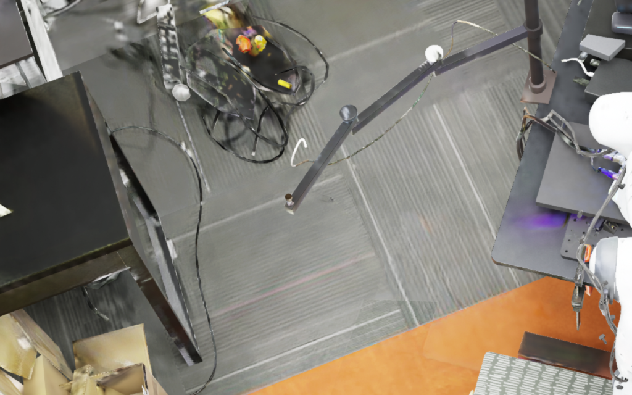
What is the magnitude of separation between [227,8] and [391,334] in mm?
1204

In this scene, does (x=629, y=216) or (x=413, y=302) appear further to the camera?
(x=413, y=302)

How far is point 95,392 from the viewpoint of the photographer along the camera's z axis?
3.80 m

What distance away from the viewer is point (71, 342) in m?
4.24

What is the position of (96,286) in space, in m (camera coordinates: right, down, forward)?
(-0.604, 0.244, 4.279)

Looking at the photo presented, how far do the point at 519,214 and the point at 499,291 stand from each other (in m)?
0.76

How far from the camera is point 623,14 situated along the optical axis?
3424mm

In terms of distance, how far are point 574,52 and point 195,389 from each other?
4.456ft

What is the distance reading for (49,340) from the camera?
3959 mm

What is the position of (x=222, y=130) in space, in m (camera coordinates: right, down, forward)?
(-0.270, -0.193, 4.489)

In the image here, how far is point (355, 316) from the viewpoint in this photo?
13.576ft

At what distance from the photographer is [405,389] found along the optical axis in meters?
4.01

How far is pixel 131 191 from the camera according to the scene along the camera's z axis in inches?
166.13

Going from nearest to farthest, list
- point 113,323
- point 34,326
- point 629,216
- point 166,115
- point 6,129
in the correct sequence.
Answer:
1. point 629,216
2. point 6,129
3. point 34,326
4. point 113,323
5. point 166,115

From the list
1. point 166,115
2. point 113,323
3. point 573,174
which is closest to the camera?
point 573,174

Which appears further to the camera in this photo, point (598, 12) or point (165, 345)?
point (165, 345)

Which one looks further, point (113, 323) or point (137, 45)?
point (137, 45)

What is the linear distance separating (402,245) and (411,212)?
0.10 m

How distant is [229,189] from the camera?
4391 mm

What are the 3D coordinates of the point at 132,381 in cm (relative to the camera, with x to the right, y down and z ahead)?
(-45.7, 45.7, 386.7)

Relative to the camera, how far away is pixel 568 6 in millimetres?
4501

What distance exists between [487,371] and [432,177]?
1020 millimetres

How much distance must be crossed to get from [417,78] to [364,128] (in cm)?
115.5
